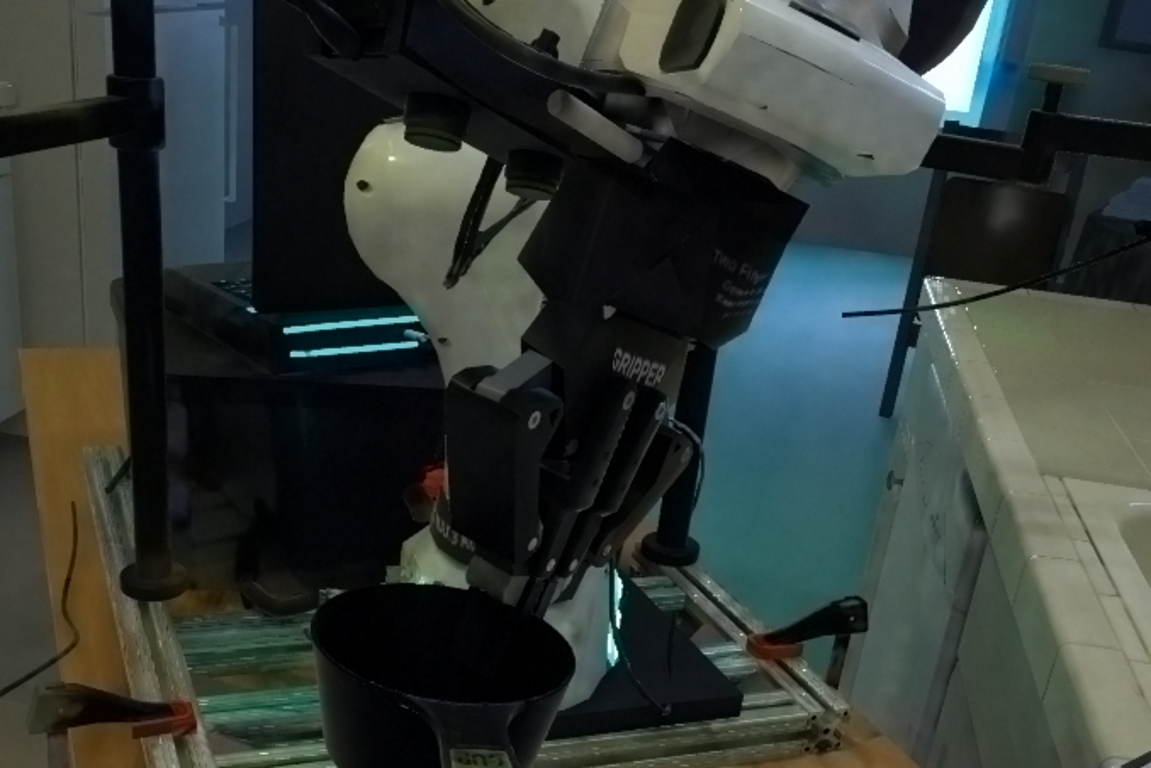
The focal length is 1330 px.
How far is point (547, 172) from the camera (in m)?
0.47
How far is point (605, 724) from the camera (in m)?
0.94
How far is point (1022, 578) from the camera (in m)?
1.10
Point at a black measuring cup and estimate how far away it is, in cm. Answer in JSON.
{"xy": [484, 762], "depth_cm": 33.9}
